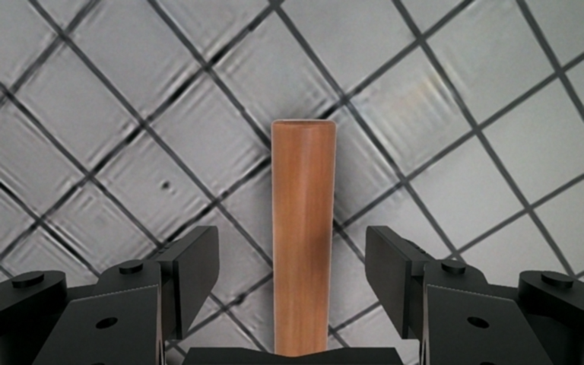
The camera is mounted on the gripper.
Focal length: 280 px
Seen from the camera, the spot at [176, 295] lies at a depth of 0.073 m.
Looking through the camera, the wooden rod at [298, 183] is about 0.105 m away.
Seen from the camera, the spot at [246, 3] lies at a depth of 0.113 m.
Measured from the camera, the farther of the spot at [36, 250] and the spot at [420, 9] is the spot at [36, 250].
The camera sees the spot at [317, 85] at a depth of 0.121 m.
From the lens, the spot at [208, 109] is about 0.124 m away.
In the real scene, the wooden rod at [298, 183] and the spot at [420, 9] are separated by 0.086 m, point to point.
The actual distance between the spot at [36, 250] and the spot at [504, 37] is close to 0.240 m.
